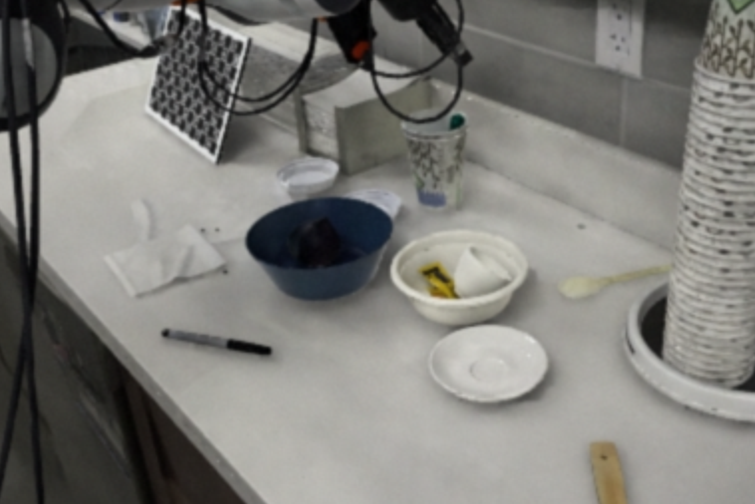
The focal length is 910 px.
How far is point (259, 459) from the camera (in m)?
0.850
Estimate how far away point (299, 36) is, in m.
1.565
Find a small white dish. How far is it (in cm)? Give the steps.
Pixel: (503, 355)
Endpoints: (428, 363), (547, 363)
Span in pixels = 547 - 428 = 119 px
Actual span ≈ 12.1 cm
Distance from the camera = focal length × actual span / span in pixels = 910 × 12.1 / 119 = 92.5 cm
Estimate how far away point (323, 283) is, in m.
1.037
